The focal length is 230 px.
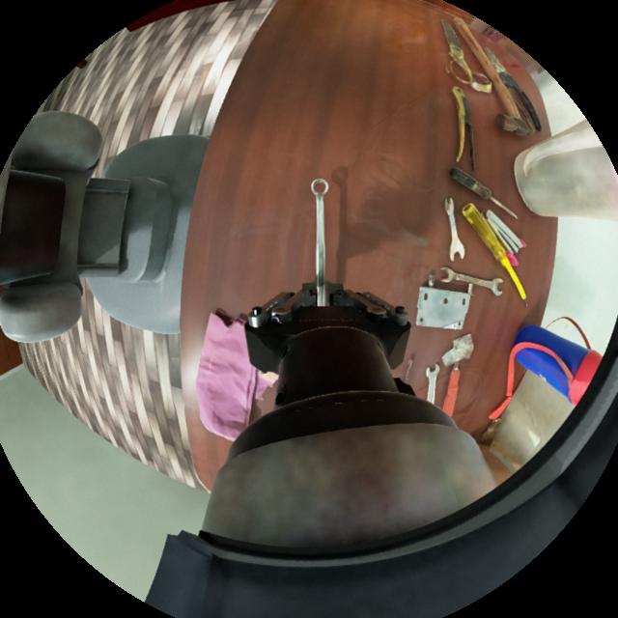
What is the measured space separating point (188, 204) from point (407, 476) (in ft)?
1.829

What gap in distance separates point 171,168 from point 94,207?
20.4cm

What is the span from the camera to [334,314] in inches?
5.28

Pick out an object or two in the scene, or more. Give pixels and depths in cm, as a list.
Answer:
- blue bottle (560,358): 17.1 cm
- long silver wrench (322,252): 21.9 cm
- open end wrench (455,247): 25.4 cm

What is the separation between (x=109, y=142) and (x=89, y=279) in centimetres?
75.4

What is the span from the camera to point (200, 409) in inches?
12.10

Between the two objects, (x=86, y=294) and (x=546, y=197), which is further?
(x=86, y=294)

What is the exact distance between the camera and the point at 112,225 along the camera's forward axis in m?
0.333

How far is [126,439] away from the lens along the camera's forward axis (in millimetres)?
979

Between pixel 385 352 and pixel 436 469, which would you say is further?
pixel 385 352

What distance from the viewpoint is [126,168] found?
1.318 ft

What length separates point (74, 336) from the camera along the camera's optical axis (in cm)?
82.4

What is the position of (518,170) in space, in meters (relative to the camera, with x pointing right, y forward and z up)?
(0.330, 0.211, 0.219)

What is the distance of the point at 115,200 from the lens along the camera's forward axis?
319mm

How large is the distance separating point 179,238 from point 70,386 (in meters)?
1.599

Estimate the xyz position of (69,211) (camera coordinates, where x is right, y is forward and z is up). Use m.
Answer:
(-0.320, 0.169, 0.129)

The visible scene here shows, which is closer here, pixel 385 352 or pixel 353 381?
pixel 353 381

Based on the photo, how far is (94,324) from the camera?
0.801m
